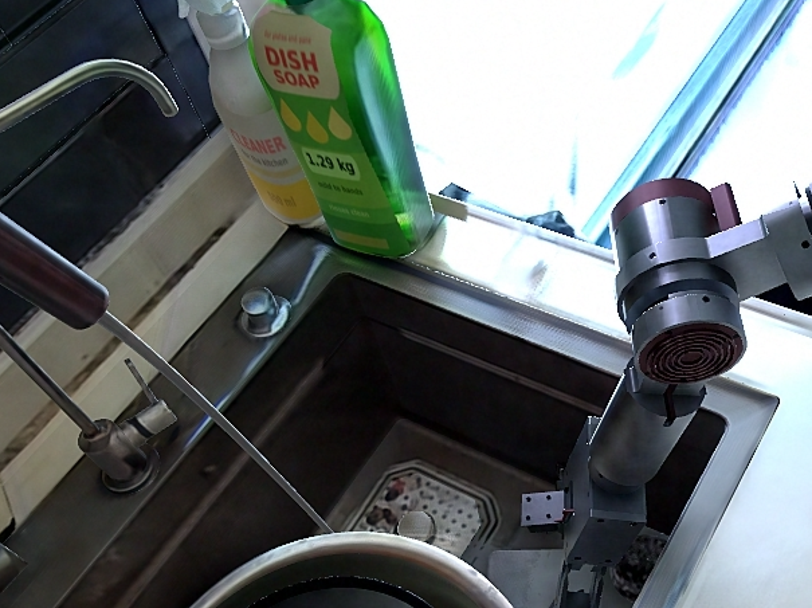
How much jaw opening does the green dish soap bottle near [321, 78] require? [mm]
96 millimetres
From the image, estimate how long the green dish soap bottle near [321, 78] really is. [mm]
213 millimetres
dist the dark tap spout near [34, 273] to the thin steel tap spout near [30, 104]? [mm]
113 millimetres
